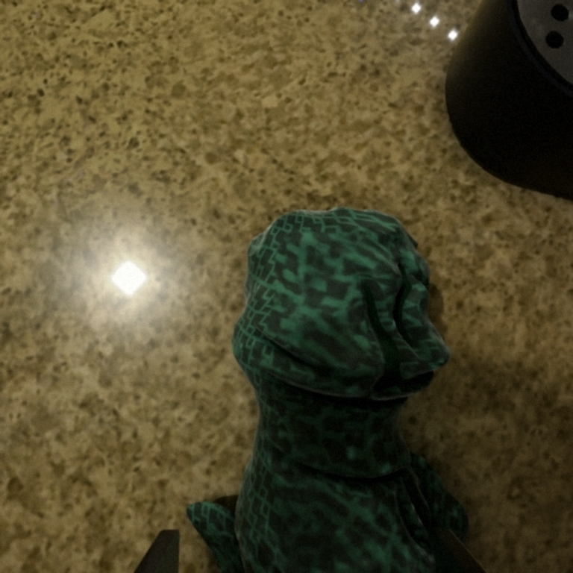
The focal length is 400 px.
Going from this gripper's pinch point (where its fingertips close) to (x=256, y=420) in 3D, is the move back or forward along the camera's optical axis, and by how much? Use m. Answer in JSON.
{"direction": "forward", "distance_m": 0.023}

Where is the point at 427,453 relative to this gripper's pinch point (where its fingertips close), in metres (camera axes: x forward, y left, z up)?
(0.020, -0.052, 0.024)

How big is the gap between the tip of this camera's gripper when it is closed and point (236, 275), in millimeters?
106

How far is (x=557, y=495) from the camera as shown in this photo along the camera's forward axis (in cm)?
16.2

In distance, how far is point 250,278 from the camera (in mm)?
151

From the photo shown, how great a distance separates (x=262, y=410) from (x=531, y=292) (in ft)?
0.42

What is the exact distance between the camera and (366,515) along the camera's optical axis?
11.4cm

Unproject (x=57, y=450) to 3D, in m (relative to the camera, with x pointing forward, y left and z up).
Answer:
(0.167, 0.096, -0.068)

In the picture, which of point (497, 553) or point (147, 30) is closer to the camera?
point (497, 553)

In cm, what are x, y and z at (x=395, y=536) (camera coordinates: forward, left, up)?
(11.4, -3.1, -7.1)

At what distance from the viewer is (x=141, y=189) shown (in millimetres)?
183

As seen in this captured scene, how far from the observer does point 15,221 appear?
18.1 centimetres

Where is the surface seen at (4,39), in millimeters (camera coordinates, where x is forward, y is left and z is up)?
(194, 138, 120)

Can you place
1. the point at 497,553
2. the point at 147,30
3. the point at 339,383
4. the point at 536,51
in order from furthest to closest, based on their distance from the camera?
the point at 147,30, the point at 497,553, the point at 536,51, the point at 339,383

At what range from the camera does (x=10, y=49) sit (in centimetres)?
19.4

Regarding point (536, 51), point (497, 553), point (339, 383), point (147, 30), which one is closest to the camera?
point (339, 383)

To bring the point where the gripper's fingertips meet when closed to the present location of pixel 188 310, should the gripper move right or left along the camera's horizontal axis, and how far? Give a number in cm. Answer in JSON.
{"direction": "left", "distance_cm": 4.9}

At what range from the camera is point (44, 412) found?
0.555 ft

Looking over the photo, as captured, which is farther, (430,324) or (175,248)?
(175,248)

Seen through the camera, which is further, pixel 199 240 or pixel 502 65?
pixel 199 240

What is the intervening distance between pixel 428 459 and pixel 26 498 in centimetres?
16.6

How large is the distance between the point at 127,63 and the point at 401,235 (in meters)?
0.16

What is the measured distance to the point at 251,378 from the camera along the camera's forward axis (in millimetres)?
135

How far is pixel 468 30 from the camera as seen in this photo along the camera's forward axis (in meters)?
0.16

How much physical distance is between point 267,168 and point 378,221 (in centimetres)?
7.1

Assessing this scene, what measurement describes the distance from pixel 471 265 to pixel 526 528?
0.11m
